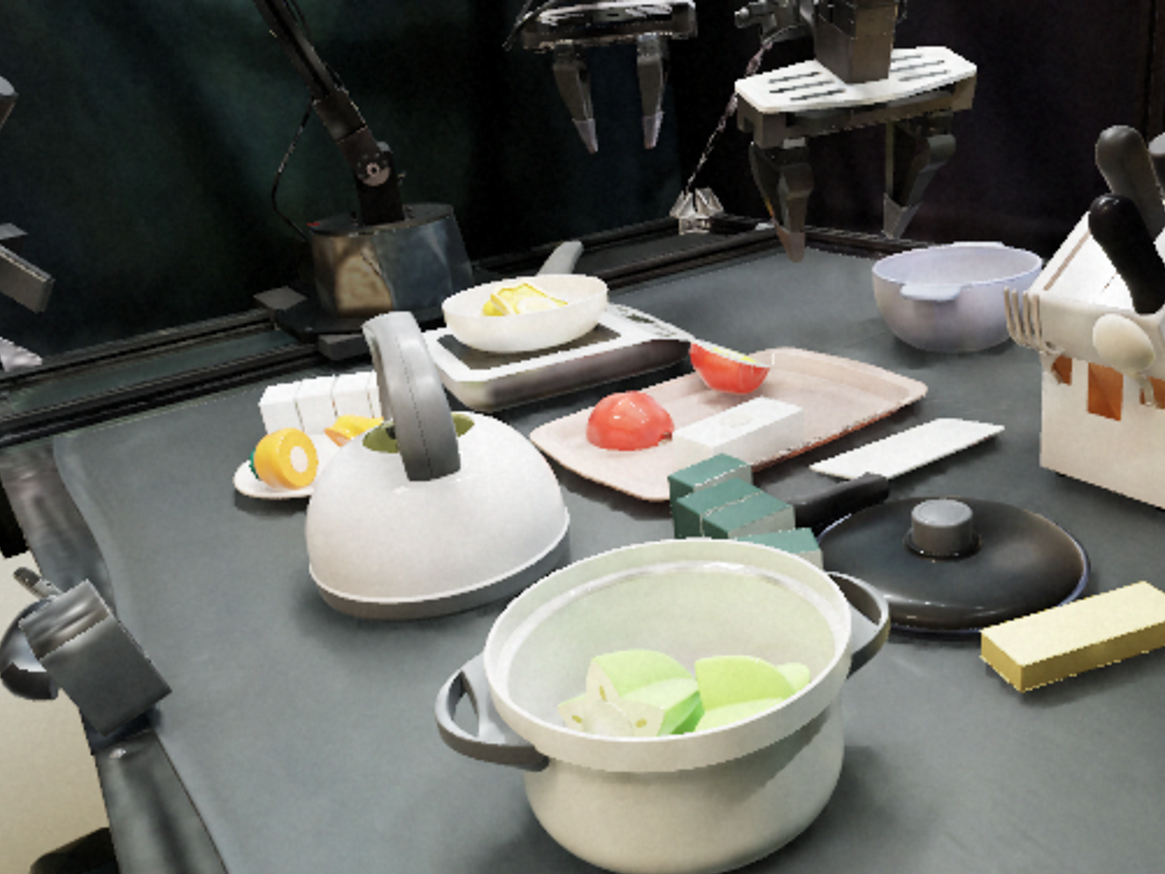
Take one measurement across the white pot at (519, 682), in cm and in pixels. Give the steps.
Real span ≈ 12.0 cm
Edges: (488, 638), (841, 761)
Span in pixels = √((841 − 488)² + (761 − 638)²) = 374 px
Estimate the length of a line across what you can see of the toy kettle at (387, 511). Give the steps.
Real span ≈ 10.9 cm
Edges: (314, 580), (487, 418)
Span in pixels = √((487 − 314)² + (580 − 418)²) = 237 px
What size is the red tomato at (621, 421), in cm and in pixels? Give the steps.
Real span ≈ 5.2 cm
Edges: (588, 421), (673, 421)
Span in pixels = 673 − 588 = 85 px
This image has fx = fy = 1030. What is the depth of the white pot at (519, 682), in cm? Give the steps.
Distance from the camera = focal length × real span / span in pixels = 1030 × 12.0 / 374 = 33.0 cm
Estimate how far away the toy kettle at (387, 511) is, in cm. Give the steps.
Distance from the camera = focal length × real span / span in pixels = 1030 × 10.9 / 237 = 47.4 cm
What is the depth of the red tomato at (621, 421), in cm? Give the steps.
Distance from the camera = focal length × real span / span in pixels = 1030 × 5.2 / 85 = 63.0 cm
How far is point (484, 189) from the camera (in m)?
1.114
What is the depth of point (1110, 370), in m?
0.484
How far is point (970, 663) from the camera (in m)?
0.397
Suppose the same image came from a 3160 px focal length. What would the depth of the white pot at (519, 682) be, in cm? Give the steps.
Distance from the camera = focal length × real span / span in pixels = 3160 × 12.0 / 374 = 101.4 cm
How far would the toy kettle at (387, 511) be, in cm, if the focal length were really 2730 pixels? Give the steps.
Distance from the camera = focal length × real span / span in pixels = 2730 × 10.9 / 237 = 125.6 cm
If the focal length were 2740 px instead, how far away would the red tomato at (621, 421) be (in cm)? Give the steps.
Distance from the camera = focal length × real span / span in pixels = 2740 × 5.2 / 85 = 167.6 cm
